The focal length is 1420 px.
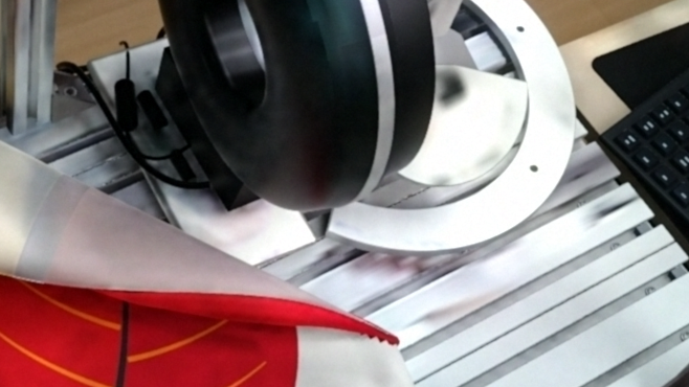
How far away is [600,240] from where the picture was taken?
1.018 metres

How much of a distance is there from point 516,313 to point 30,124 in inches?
14.14

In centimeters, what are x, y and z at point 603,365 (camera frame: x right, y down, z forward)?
(17.5, 11.6, 96.4)

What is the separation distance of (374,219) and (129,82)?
0.195 metres

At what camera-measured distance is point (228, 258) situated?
35.92 inches

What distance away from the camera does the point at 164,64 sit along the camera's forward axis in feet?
3.190

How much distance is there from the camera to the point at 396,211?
0.984m

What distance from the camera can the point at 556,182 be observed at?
3.357 ft

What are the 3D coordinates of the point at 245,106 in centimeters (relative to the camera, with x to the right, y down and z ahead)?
(-6.3, -5.5, 89.4)

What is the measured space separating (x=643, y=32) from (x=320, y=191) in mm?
416

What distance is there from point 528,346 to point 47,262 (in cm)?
32.6

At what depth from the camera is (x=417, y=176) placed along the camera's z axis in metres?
0.919

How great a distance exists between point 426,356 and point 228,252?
0.148 meters

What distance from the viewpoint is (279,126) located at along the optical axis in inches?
32.84

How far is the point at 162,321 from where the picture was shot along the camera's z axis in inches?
36.07

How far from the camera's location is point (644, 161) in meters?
1.052

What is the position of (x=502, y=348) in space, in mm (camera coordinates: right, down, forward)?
(106, 104, 956)

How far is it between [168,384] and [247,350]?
57mm
